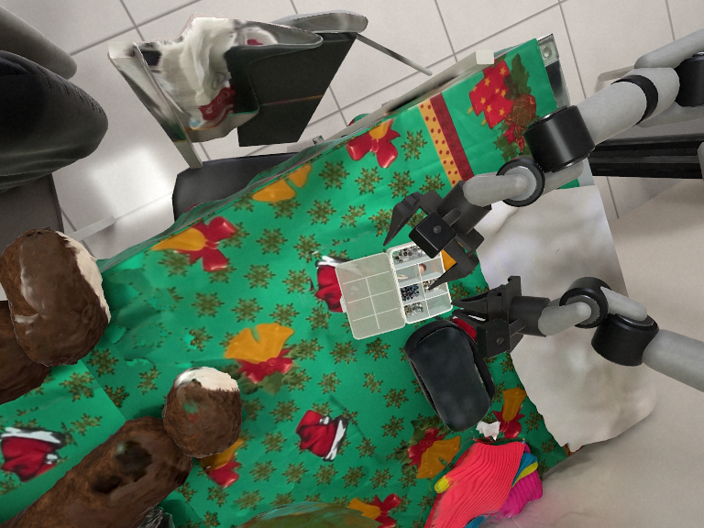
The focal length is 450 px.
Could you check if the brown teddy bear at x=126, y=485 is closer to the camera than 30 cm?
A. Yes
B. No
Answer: B.
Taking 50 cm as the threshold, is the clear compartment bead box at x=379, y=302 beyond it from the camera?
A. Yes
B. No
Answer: A.
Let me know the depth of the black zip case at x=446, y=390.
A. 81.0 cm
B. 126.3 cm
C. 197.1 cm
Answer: A.
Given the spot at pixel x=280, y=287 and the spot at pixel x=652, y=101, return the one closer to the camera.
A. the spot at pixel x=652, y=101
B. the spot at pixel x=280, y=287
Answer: A.
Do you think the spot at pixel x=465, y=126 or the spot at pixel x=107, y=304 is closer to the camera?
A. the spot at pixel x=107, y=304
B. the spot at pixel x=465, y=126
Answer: A.
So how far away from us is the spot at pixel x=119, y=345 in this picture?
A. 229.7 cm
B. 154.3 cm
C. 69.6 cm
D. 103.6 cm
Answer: C.
